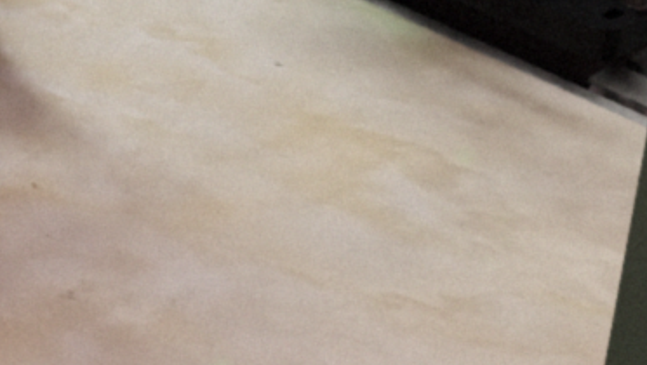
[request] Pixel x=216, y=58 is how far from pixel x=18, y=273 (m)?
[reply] 0.20
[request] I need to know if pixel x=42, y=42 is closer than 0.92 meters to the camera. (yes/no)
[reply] No.
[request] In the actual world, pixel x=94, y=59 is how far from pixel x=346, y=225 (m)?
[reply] 0.15
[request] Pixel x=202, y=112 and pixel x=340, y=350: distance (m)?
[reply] 0.18
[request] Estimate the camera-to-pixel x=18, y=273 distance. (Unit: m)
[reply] 1.49
